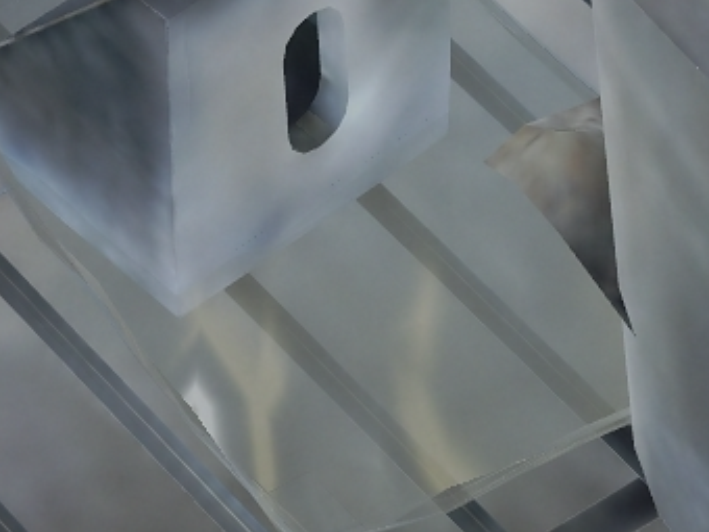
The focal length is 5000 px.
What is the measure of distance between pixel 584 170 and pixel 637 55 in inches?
2.01

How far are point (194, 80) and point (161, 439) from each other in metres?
0.041

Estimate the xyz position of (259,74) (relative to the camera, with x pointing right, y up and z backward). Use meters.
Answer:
(-0.010, 0.020, -0.521)

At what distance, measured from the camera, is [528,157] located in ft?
1.659

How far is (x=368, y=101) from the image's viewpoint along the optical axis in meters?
0.539

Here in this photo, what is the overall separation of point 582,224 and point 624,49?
4.9 cm

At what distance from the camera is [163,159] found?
20.44 inches

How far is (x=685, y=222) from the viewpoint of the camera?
462 mm

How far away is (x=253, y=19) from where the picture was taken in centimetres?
51.4

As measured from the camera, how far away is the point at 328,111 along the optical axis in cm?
53.9

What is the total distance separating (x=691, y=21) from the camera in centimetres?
40.1

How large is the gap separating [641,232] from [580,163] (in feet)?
0.092

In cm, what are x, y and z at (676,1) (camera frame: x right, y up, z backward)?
(2.6, 2.1, -40.2)

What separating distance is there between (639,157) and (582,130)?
42mm

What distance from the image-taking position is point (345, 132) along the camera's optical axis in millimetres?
539

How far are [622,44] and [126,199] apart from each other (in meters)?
0.090

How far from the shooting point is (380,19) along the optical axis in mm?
532

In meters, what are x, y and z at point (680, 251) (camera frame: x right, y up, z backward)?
(0.031, 0.001, -0.467)
